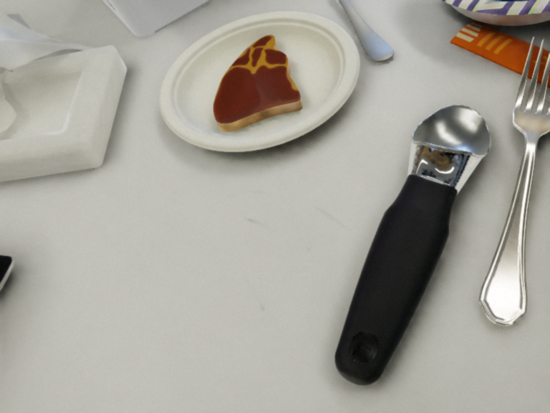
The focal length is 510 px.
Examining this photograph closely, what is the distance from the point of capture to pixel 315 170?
13.07 inches

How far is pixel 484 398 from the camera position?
9.17 inches

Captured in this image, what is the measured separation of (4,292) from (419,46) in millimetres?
338

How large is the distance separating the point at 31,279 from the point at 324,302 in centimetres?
19.5

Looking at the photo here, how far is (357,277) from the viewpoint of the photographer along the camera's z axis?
11.09 inches

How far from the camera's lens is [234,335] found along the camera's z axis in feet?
0.911

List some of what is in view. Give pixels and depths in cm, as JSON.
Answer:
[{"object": "silver fork", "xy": [502, 273], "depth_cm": 26.2}, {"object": "toy steak", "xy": [253, 74], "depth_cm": 38.0}, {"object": "silver spoon", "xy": [370, 46], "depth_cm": 38.6}, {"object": "orange strip", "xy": [500, 46], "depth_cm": 35.2}]

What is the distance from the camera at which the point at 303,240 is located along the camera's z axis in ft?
0.994

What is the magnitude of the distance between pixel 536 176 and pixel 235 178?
0.186 metres

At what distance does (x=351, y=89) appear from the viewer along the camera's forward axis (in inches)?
13.63

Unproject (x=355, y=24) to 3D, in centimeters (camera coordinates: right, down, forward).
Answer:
(6.4, -14.5, 40.3)

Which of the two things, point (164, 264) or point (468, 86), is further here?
point (468, 86)

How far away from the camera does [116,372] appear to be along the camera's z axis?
0.281m

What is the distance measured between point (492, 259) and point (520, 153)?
0.076 metres

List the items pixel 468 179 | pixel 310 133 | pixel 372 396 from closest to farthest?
pixel 372 396 < pixel 468 179 < pixel 310 133

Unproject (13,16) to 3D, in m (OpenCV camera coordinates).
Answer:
(-0.282, -0.204, 0.545)

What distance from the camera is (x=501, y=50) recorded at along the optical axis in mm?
350

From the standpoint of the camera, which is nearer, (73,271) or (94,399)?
(94,399)
